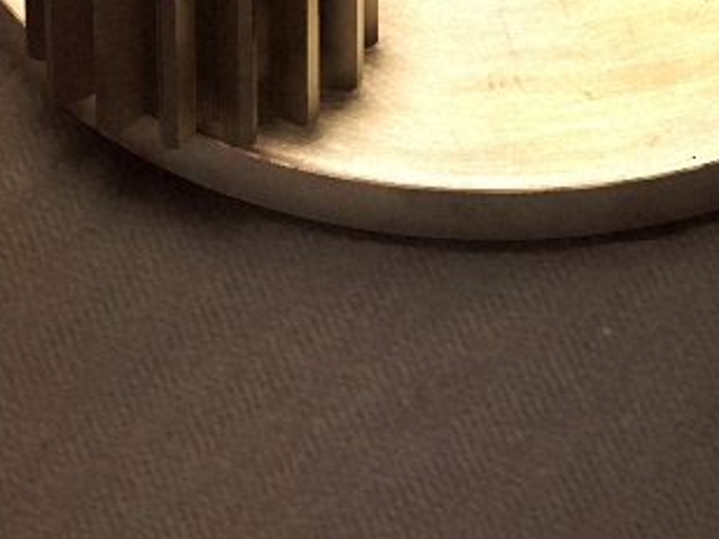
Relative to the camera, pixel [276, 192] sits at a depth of 79cm.
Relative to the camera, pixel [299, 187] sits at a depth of 79cm.
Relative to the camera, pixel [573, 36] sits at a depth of 81cm.
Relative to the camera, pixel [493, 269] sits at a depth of 79cm.
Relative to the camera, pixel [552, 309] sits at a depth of 78cm.
